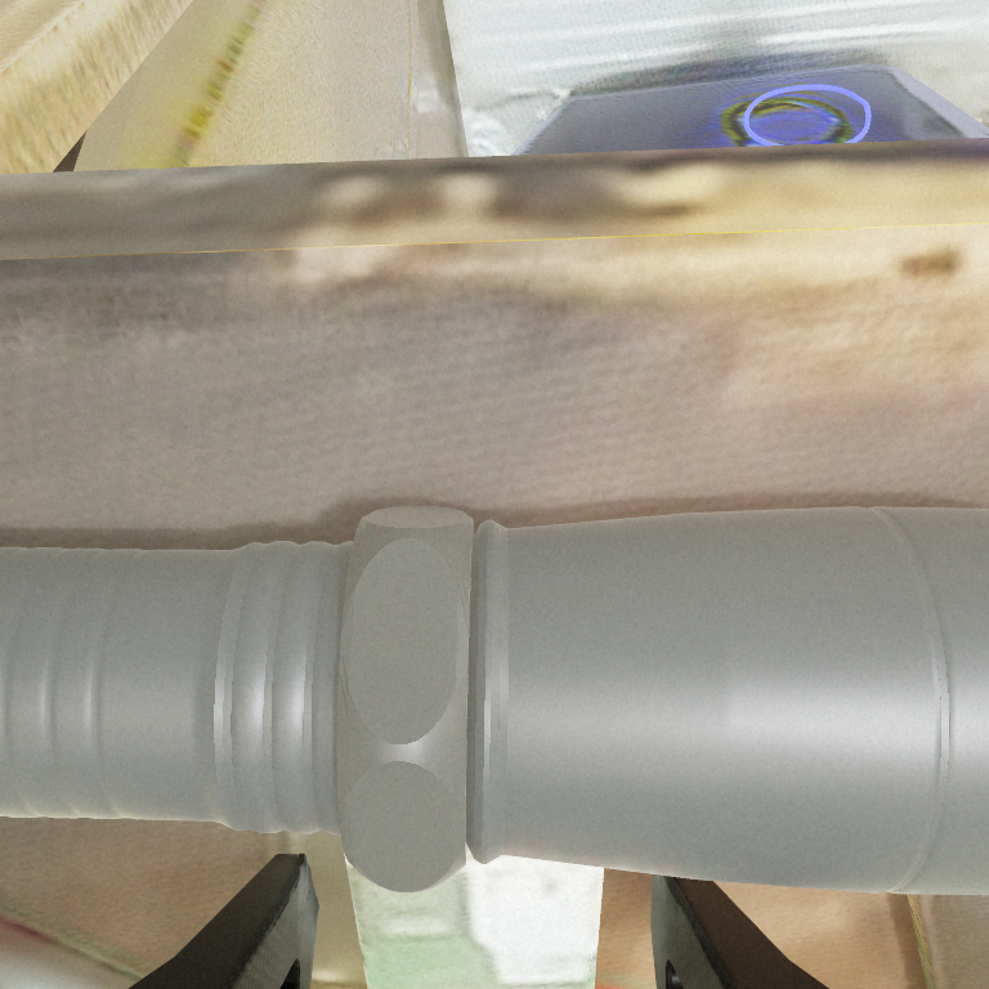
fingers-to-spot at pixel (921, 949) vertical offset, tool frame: down by 1.6 cm
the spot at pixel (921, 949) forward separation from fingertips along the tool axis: 0.5 cm
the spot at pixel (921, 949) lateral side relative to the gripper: right
